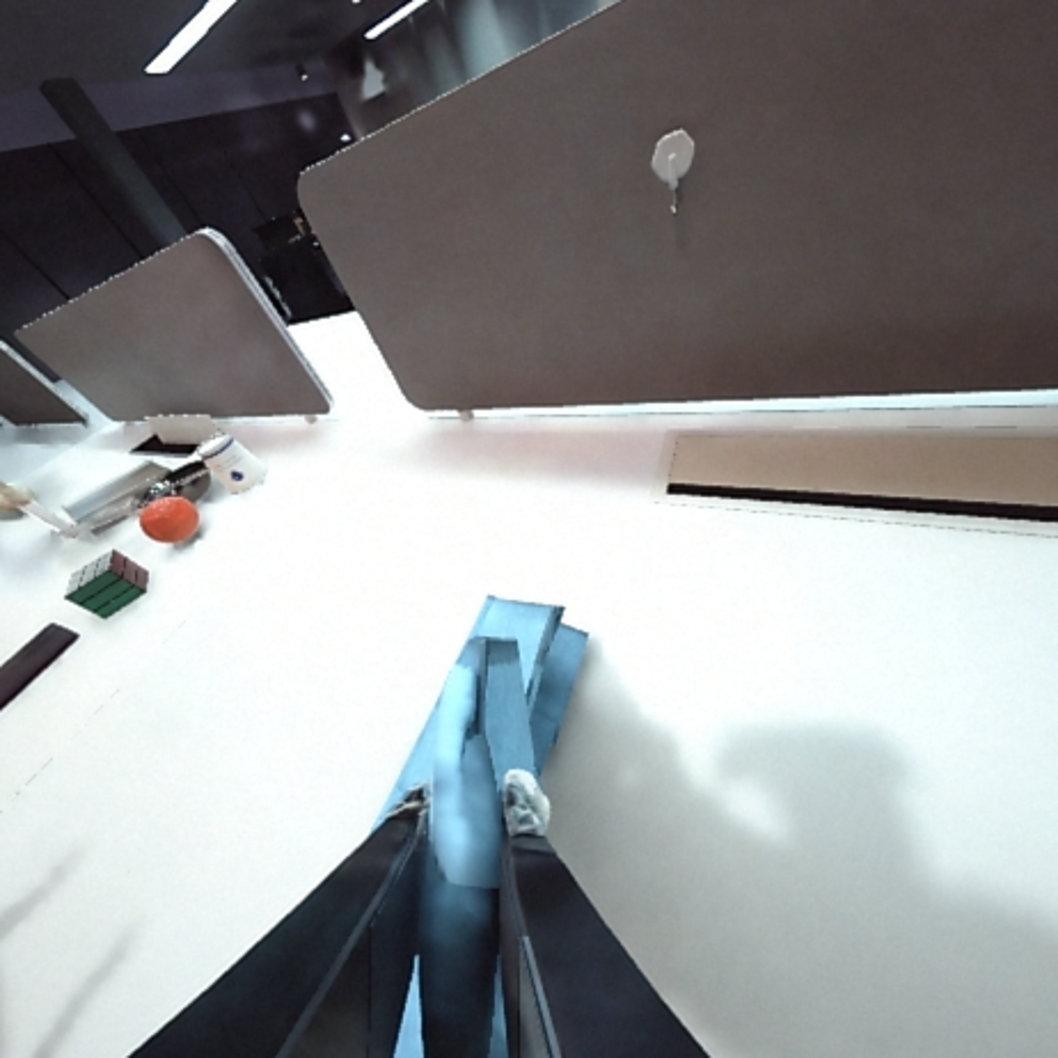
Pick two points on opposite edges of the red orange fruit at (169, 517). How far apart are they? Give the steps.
Physical size ≈ 7.2 cm
Edges: (169, 497), (169, 544)
Size in the image = 544 - 497 = 47 px
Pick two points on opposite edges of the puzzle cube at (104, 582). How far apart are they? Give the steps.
Physical size ≈ 7.5 cm
Edges: (91, 562), (122, 609)
Size in the image = sqrt((122 - 91)^2 + (609 - 562)^2) = 56 px
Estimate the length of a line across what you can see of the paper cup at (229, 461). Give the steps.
Physical size ≈ 10.6 cm
Edges: (208, 439), (253, 485)
Size in the image = sqrt((253 - 208)^2 + (485 - 439)^2) = 64 px
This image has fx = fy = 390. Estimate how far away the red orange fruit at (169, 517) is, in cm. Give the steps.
Depth = focal length * physical size / size in the image = 390 * 7.2 / 47 = 59.7 cm
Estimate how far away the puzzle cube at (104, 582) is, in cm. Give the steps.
Depth = focal length * physical size / size in the image = 390 * 7.5 / 56 = 52.2 cm
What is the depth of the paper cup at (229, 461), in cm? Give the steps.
Depth = focal length * physical size / size in the image = 390 * 10.6 / 64 = 64.6 cm
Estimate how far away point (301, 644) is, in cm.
40.0
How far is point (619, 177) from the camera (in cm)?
32.9
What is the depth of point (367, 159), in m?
0.400
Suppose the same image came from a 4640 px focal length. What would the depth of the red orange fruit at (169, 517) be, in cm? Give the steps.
Depth = focal length * physical size / size in the image = 4640 * 7.2 / 47 = 710.8 cm
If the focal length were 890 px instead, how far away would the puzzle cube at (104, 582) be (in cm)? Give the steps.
Depth = focal length * physical size / size in the image = 890 * 7.5 / 56 = 119.2 cm
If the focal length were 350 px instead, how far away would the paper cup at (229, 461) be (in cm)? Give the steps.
Depth = focal length * physical size / size in the image = 350 * 10.6 / 64 = 58.0 cm
